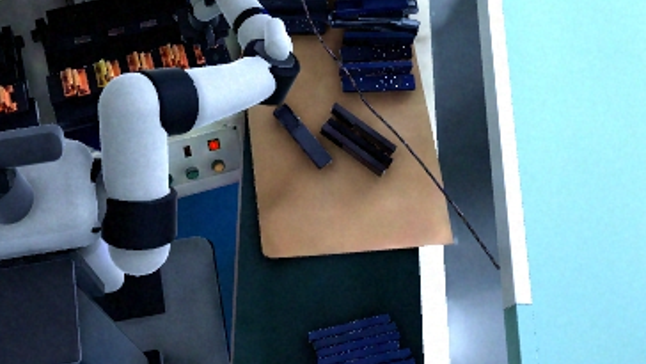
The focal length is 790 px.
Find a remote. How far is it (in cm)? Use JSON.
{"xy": [380, 6], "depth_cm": 166.1}
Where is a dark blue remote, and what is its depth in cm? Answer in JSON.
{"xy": [345, 347], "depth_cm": 141.9}
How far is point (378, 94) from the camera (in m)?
1.662
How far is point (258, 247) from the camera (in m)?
1.527
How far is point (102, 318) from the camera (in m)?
1.214
